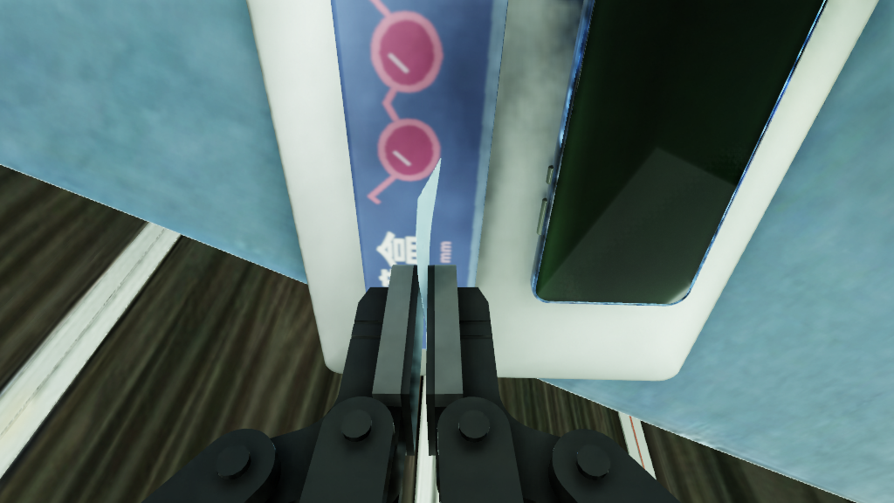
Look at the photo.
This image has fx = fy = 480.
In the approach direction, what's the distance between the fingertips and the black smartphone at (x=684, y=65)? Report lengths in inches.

Around 3.4 inches to go.

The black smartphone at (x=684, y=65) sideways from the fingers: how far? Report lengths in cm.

8.5 centimetres right to line up with the black smartphone at (x=684, y=65).

